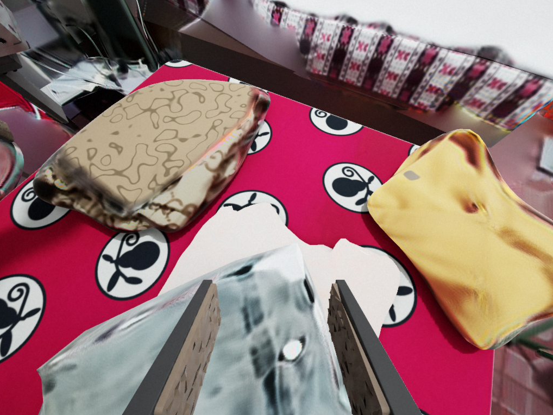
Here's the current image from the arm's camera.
Measured from the camera, the folded patterned clothing @ <151, 130> is 36.1 cm away.
Of the spot at pixel <489, 339> and the spot at pixel <206, 397>, the shallower in depth is the spot at pixel <206, 397>.
The depth at the spot at pixel <355, 301> is 7.7 cm.
The distance of the folded patterned clothing @ <151, 130> from the folded yellow garment @ <466, 274> is about 54.5 cm.
The depth of the folded yellow garment @ <466, 274> is 25.0 cm.
Seen from the camera, the spot at pixel <487, 217> lies at a depth of 28.6 cm.
The distance between the lens and the spot at pixel <345, 241> is 30.0 cm.
